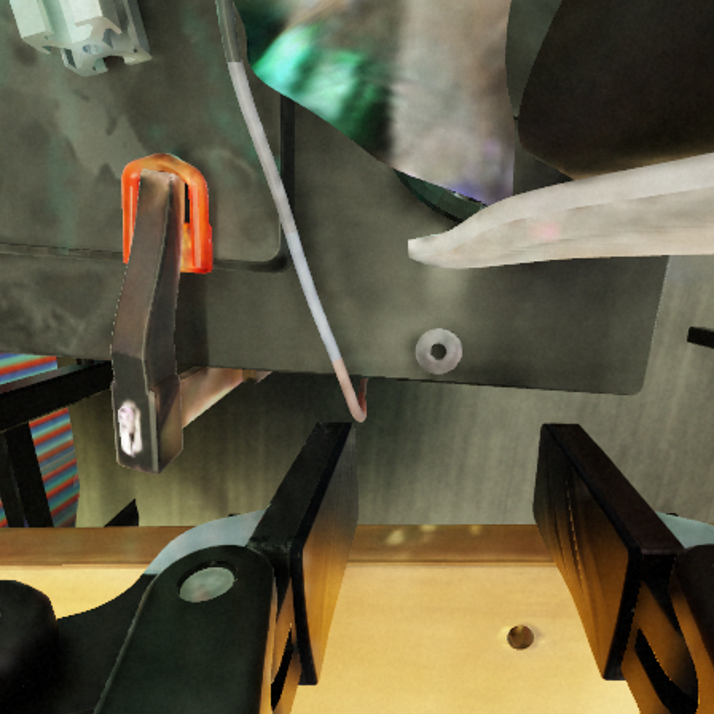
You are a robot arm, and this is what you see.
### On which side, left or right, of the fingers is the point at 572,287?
Right.

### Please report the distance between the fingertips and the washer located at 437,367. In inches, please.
4.0 inches.

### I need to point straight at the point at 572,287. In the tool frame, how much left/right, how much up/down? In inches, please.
Right: 2.3 inches and up: 0.9 inches.

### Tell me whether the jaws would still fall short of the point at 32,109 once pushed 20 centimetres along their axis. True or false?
False.

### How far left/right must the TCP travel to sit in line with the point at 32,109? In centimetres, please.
Left: 14.0 centimetres.

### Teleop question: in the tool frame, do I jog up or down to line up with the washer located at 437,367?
Down.

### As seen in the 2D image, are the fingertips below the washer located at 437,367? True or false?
True.

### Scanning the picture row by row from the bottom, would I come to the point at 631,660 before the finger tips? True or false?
True.

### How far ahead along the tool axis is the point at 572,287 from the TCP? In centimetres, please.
10.7 centimetres.

